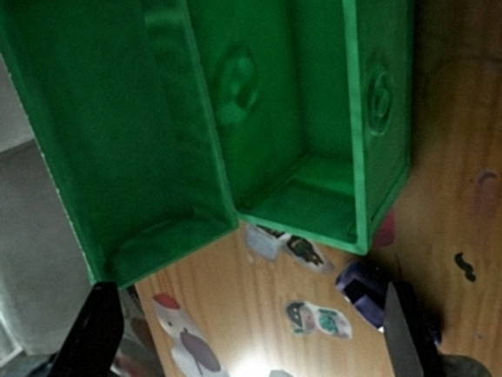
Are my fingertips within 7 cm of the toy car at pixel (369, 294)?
Nope.
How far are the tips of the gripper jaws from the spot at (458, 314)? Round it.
Approximately 0.18 m.
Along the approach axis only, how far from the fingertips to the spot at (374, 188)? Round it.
Approximately 0.06 m.
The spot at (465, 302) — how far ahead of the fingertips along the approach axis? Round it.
Approximately 0.09 m.
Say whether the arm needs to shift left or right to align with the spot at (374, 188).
Right.
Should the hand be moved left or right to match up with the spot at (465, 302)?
Right.
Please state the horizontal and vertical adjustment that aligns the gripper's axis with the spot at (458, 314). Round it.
Right 0.12 m and down 0.10 m.
